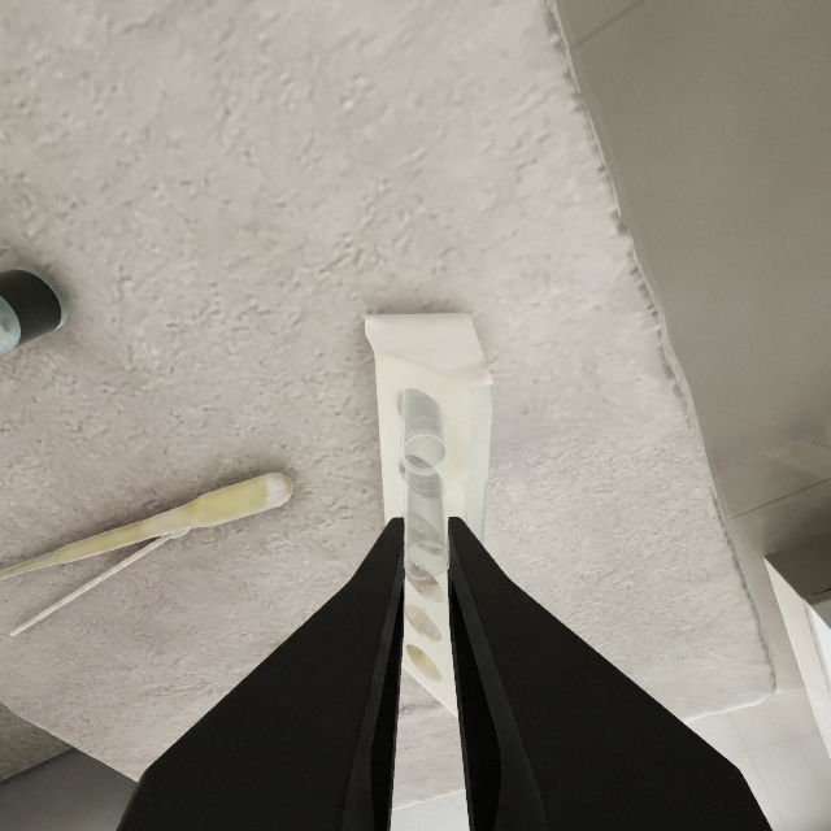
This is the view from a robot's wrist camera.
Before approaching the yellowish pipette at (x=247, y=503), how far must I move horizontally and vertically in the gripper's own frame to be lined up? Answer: It's 69 millimeters left and 36 millimeters down.
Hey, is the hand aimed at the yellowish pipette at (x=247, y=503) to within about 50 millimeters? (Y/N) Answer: N
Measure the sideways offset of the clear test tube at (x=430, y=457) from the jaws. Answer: Something like 1 millimeter right.
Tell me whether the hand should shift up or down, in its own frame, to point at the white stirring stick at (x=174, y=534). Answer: Move the gripper down.
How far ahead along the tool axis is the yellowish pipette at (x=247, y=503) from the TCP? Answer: Approximately 58 millimeters.
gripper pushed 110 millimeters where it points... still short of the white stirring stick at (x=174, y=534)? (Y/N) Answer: N
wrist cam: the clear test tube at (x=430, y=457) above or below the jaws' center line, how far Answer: Approximately 18 millimeters up.
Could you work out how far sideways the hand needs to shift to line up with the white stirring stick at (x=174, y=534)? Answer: About 109 millimeters left, I think.
